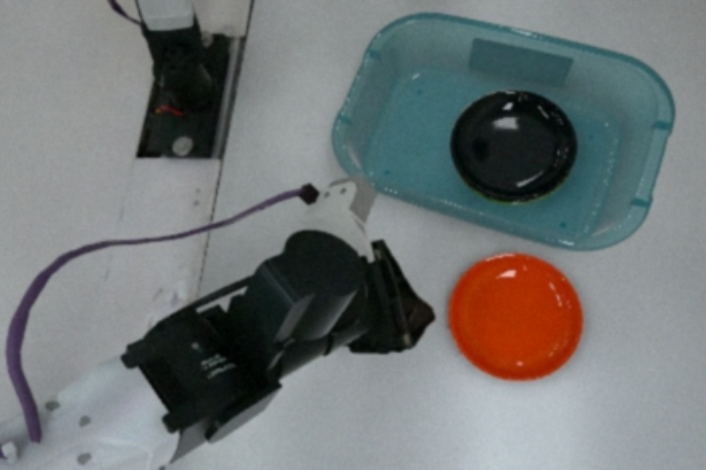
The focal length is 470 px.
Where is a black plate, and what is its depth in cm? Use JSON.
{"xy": [506, 136], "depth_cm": 59.1}
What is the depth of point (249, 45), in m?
0.711
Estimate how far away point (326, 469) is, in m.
0.551
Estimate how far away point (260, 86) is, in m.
0.692
